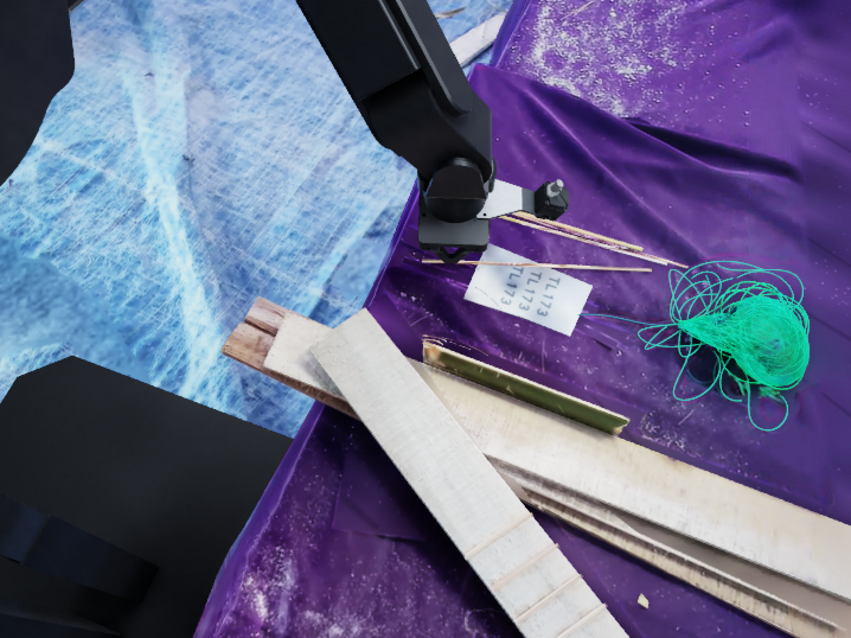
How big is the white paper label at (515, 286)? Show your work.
Physical span ≈ 12.0 cm
Edge pixels: (475, 272), (581, 310)
Span in the image = √((581 − 475)² + (310 − 272)²) = 113 px
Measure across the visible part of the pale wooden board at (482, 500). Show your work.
Physical span ≈ 7.1 cm
Edge pixels: (444, 530), (505, 483)
Span in the image = √((505 − 444)² + (530 − 483)²) = 77 px
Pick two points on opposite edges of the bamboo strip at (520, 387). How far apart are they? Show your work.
Physical span ≈ 20.5 cm
Edge pixels: (423, 348), (623, 429)
Span in the image = √((623 − 423)² + (429 − 348)²) = 216 px
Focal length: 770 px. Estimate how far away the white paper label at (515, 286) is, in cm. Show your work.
Depth = focal length × physical span / span in the image = 770 × 12.0 / 113 = 81.8 cm
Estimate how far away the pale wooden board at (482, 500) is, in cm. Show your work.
Depth = focal length × physical span / span in the image = 770 × 7.1 / 77 = 71.0 cm
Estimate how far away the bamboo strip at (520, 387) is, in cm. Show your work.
Depth = focal length × physical span / span in the image = 770 × 20.5 / 216 = 73.1 cm
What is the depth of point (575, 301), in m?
0.819
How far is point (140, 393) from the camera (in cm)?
115.9
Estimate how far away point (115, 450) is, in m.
1.122
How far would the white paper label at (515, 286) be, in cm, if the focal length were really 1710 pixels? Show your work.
Depth = focal length × physical span / span in the image = 1710 × 12.0 / 113 = 181.6 cm
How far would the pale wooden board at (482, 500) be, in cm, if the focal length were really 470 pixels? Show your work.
Depth = focal length × physical span / span in the image = 470 × 7.1 / 77 = 43.3 cm
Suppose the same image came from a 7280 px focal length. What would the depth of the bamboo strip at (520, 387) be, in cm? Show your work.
Depth = focal length × physical span / span in the image = 7280 × 20.5 / 216 = 690.9 cm
